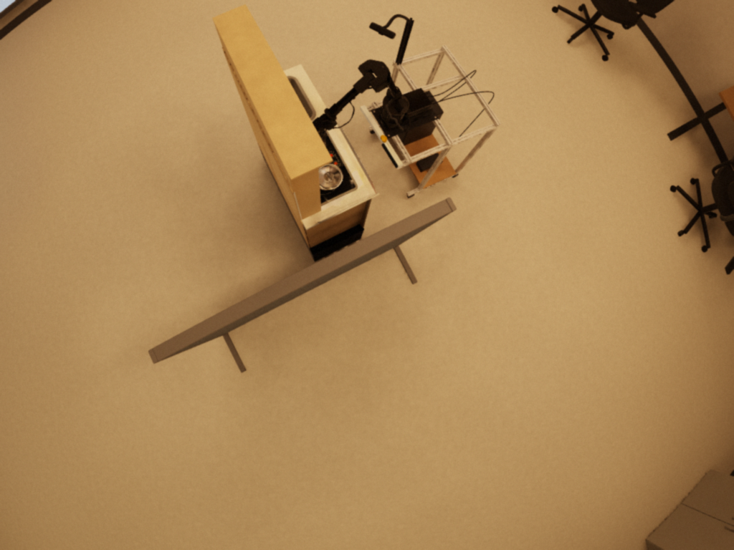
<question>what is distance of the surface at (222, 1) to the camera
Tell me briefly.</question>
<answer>2.1 m from the camera.</answer>
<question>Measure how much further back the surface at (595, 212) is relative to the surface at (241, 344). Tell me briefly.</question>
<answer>Roughly 0.3 m.</answer>
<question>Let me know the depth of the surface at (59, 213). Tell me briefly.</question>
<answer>Its depth is about 1.9 m.</answer>
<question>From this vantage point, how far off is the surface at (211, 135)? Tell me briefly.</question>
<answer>Approximately 2.0 m.</answer>
